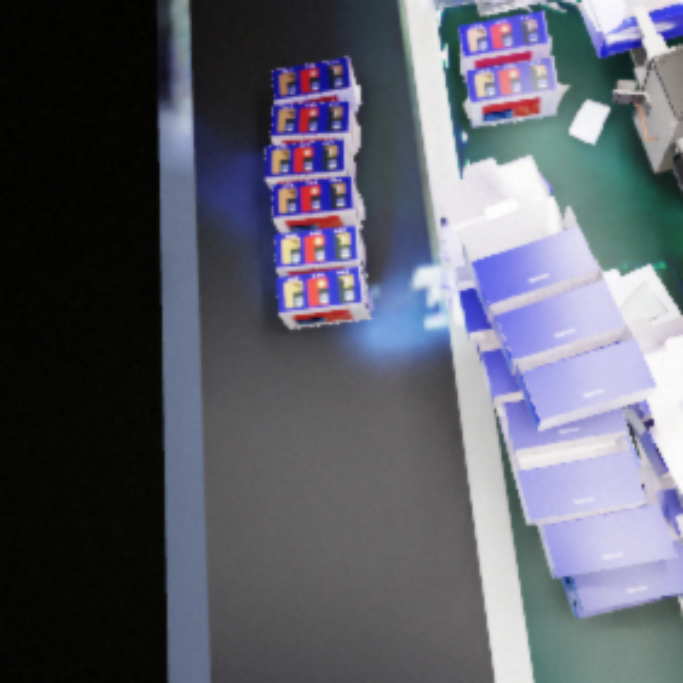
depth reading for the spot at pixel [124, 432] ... 1.39 meters
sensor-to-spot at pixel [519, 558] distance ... 1.27 meters
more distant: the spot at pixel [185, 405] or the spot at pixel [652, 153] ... the spot at pixel [185, 405]
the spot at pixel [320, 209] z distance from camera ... 1.36 meters
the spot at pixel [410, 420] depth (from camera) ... 1.34 meters
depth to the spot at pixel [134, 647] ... 1.31 meters
